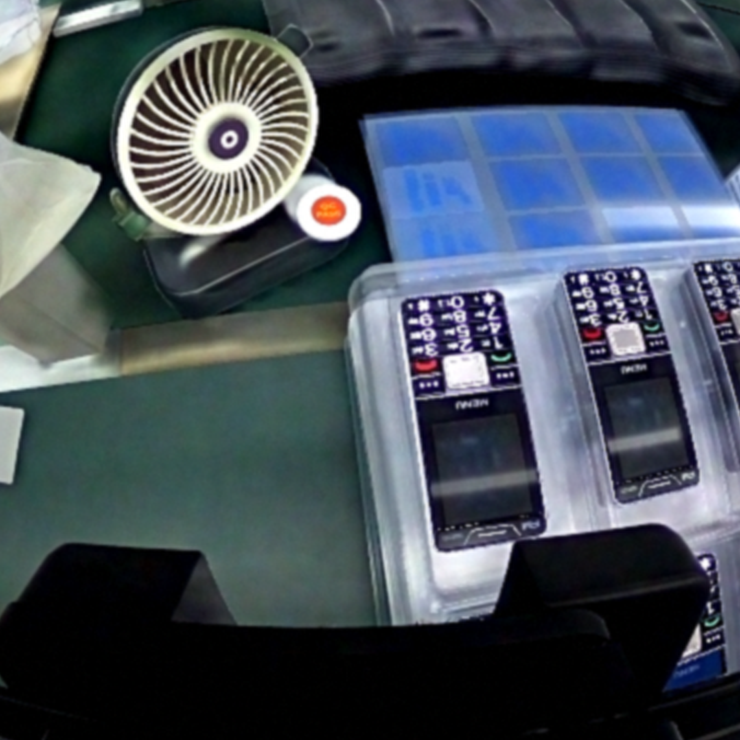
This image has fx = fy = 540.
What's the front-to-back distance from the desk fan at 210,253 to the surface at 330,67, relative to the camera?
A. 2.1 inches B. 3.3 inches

A.

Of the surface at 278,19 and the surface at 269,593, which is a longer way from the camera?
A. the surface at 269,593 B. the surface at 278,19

B.

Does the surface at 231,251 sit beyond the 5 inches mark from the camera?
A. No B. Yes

B.

